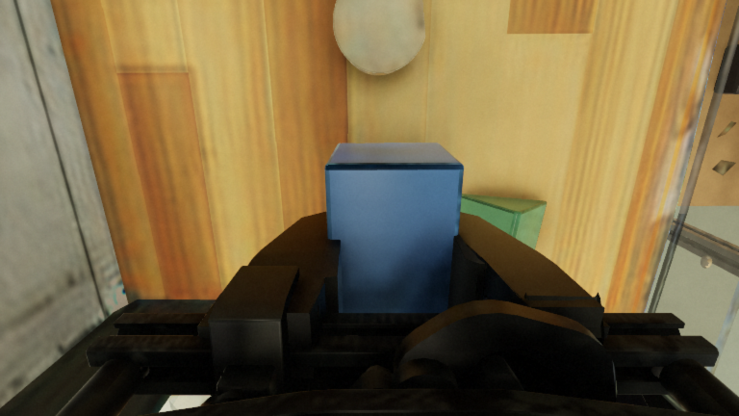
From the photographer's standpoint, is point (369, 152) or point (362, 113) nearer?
point (369, 152)

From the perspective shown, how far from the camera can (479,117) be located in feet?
0.477

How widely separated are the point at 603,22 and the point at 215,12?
14.3cm

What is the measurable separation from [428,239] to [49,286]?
0.140 metres

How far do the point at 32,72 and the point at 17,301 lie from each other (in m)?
0.078

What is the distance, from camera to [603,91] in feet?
0.466

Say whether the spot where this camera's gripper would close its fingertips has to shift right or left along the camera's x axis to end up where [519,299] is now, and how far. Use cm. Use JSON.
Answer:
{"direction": "right", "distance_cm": 1.7}

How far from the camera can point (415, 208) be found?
0.253 feet

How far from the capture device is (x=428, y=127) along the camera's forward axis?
14.7 centimetres

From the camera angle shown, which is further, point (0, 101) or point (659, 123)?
point (659, 123)

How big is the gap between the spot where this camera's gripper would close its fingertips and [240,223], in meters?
0.085

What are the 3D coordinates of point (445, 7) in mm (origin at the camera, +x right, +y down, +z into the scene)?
(28, -73, 133)

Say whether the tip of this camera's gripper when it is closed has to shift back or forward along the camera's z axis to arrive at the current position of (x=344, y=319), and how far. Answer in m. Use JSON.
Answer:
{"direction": "back", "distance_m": 0.039}

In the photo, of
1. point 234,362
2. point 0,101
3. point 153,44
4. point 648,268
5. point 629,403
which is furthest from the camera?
point 629,403

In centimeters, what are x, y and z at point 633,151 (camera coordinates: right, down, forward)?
(10.8, -2.3, 15.0)

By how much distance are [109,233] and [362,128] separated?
122 mm

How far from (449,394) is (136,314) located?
0.057 metres

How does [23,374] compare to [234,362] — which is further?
[23,374]

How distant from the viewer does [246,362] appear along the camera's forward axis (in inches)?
2.08

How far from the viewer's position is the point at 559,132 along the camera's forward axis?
0.147 meters

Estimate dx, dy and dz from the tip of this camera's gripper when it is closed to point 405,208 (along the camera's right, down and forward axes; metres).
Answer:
(0.002, -0.010, -0.026)

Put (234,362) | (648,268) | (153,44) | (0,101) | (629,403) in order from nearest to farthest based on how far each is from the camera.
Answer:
(234,362), (0,101), (153,44), (648,268), (629,403)

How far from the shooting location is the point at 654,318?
64 mm

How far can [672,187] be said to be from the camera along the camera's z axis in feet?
0.507

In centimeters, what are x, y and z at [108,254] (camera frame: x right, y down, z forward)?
(-11.5, 2.1, 16.1)

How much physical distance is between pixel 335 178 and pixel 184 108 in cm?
10.2

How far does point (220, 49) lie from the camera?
0.452 feet
